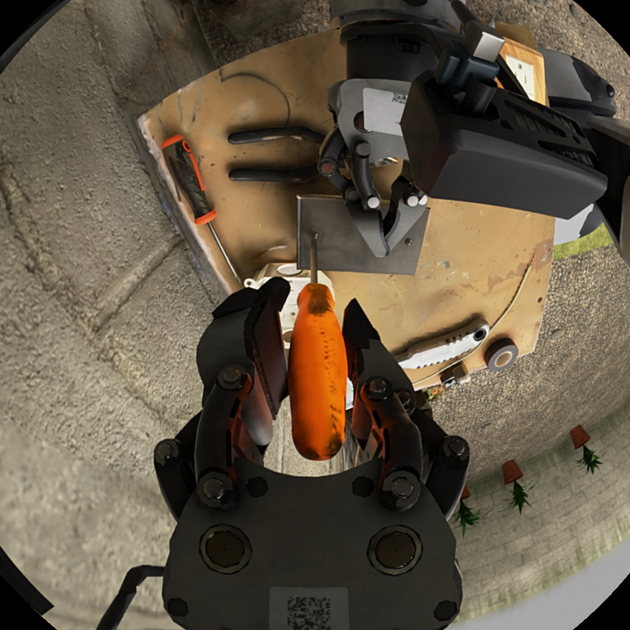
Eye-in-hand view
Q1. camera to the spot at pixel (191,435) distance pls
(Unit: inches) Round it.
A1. The camera is 3 inches from the spot at pixel (191,435).

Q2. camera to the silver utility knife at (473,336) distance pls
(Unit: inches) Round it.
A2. The camera is 13 inches from the silver utility knife at (473,336).

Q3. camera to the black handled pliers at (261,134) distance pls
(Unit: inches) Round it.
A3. The camera is 8 inches from the black handled pliers at (261,134).

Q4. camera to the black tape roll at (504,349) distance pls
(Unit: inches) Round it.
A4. The camera is 14 inches from the black tape roll at (504,349).

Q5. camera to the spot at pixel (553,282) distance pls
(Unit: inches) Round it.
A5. The camera is 46 inches from the spot at pixel (553,282).

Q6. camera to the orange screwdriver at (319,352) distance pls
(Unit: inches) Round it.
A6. The camera is 4 inches from the orange screwdriver at (319,352).

